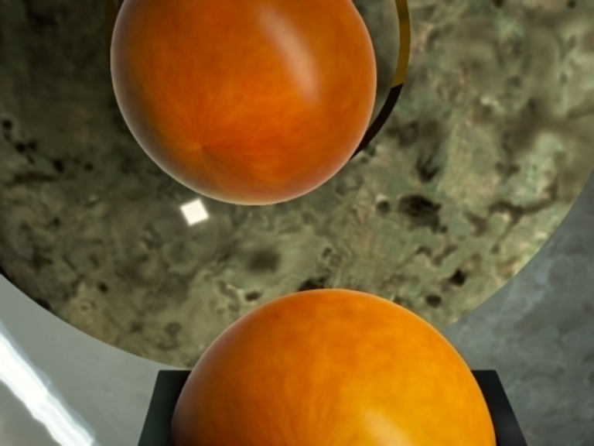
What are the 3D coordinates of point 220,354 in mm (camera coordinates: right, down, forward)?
(-13, 23, 116)

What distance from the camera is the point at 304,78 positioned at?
14.4 centimetres

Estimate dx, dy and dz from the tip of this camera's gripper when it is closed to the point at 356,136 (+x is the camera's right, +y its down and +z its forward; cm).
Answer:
(0.8, -5.8, 1.9)

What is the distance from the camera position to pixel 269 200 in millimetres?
168

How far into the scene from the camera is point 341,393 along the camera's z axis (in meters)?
0.102

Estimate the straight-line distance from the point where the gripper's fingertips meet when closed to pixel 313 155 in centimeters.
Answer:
5.4

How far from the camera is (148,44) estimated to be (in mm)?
146

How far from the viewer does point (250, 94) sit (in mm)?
143

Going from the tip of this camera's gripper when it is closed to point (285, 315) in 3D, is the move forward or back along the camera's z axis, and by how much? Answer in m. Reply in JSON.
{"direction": "back", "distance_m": 0.029}

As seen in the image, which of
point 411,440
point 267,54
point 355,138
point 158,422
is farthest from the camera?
point 355,138

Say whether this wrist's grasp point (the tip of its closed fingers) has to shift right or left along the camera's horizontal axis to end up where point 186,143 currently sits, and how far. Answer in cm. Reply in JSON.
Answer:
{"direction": "left", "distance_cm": 3.2}

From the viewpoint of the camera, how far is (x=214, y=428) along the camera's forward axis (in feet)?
0.349

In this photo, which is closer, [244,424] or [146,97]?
[244,424]

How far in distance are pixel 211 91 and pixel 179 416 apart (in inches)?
2.67

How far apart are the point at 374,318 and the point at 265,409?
0.080ft

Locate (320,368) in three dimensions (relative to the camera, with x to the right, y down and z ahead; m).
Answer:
(0.004, 0.023, 0.105)

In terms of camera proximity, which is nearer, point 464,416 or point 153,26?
point 464,416

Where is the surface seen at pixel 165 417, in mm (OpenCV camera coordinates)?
(-24, 36, 122)

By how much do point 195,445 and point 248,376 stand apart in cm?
1.4

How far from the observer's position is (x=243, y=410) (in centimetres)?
10.5

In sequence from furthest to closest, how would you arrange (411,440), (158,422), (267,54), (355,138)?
(355,138), (267,54), (158,422), (411,440)

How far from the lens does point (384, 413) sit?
3.98 inches

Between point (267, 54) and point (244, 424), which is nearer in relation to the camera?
point (244, 424)

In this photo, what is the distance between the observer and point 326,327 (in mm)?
111

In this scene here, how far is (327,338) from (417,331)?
0.017 metres
